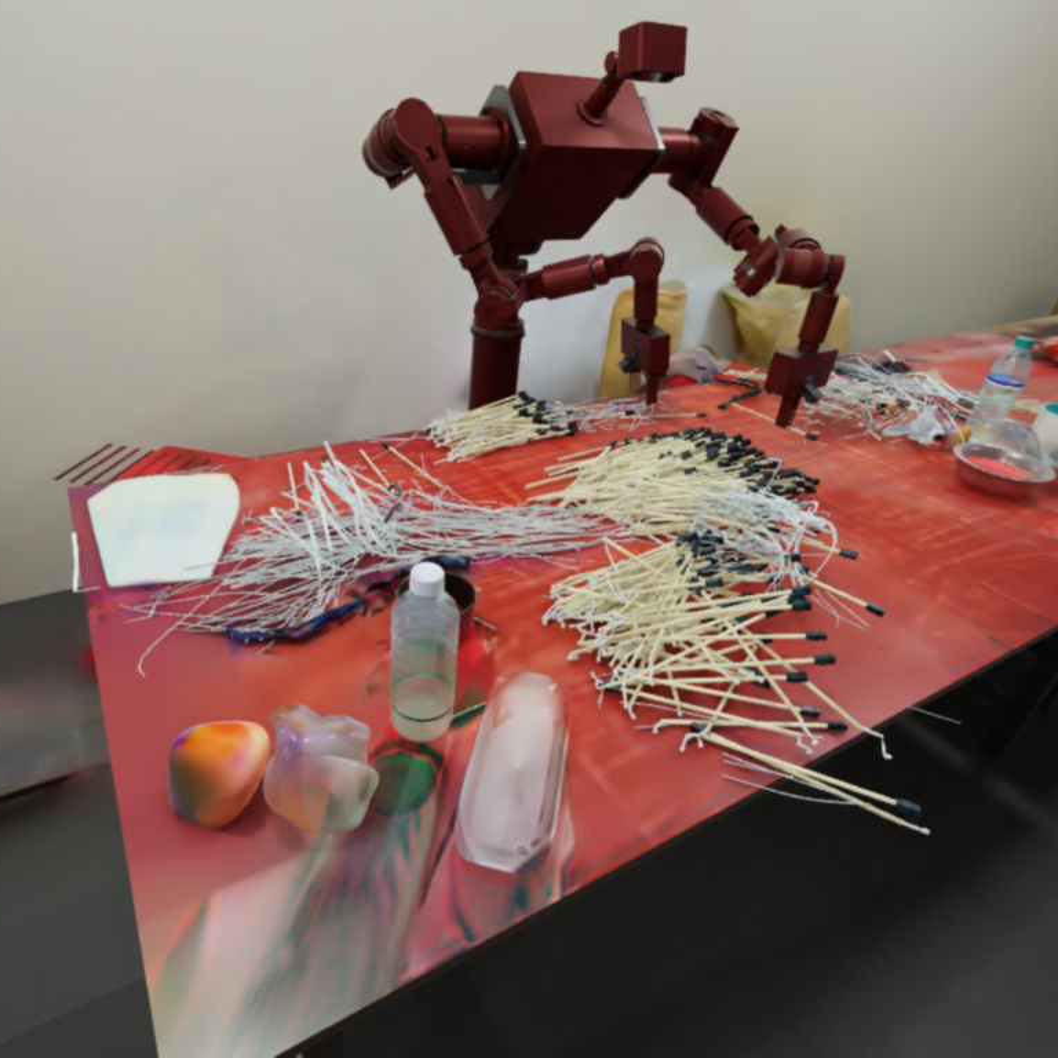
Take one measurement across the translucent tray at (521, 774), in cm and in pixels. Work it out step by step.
Real span ≈ 9.1 cm
Edge pixels: (469, 759), (562, 782)
Span in the image = √((562 − 469)² + (782 − 759)²) = 96 px
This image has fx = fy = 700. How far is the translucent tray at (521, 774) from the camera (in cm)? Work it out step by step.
Depth = focal length × real span ÷ span in the image = 700 × 9.1 ÷ 96 = 66.4 cm
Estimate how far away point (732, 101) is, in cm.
220.2
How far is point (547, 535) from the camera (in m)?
1.088
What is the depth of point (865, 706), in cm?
80.9
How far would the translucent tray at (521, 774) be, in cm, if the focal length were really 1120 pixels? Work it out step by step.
Depth = focal length × real span ÷ span in the image = 1120 × 9.1 ÷ 96 = 106.2 cm
